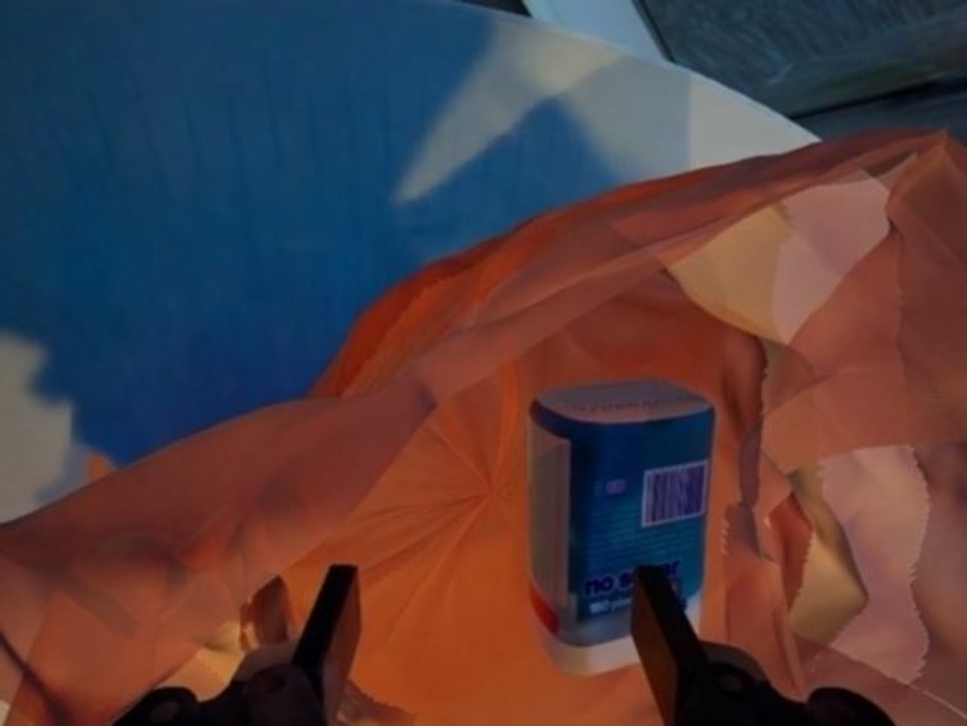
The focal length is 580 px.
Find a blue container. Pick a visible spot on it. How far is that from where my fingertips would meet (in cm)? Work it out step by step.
Where the fingertips would meet: at (496, 578), depth: about 16.7 cm
Blue container: at (614, 515), depth: about 18.0 cm
Forward = object depth - fingertip depth = 18.0 - 16.7 = 1.3 cm
Right of the fingertips: about 3.7 cm
Down from the fingertips: about -1.5 cm
Distance = sqrt(forward^2 + right^2 + down^2) = sqrt(1.3^2 + 3.7^2 + (-1.5)^2) = 4.2 cm
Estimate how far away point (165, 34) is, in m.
0.155
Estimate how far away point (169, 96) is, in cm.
15.8
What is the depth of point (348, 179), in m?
0.176
